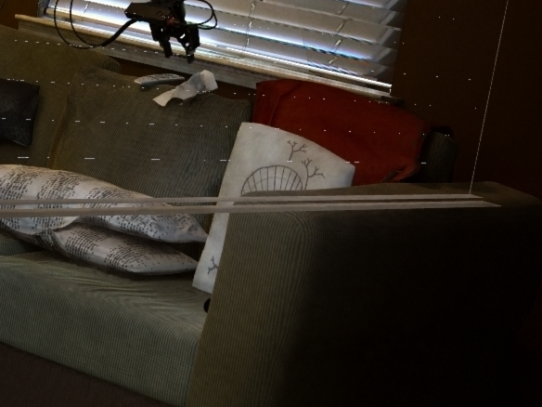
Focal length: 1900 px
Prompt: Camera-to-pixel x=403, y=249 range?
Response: 3.87 meters

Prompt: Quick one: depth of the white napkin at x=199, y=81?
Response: 4.71 meters

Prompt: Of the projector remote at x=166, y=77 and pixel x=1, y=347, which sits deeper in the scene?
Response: the projector remote at x=166, y=77

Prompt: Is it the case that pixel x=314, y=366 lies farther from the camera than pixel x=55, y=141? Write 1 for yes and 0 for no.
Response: 0

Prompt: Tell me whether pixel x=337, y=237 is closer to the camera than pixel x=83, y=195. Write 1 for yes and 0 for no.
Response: 1

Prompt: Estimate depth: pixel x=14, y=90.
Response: 4.91 meters

